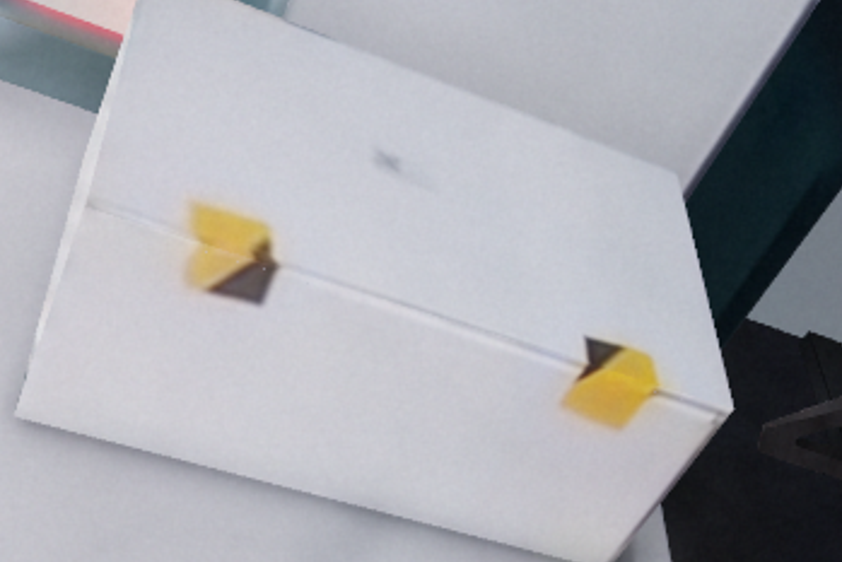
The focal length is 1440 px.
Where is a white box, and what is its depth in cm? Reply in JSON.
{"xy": [269, 254], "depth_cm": 65.8}
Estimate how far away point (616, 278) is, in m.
0.77
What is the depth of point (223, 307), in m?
0.67
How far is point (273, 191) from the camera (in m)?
0.70
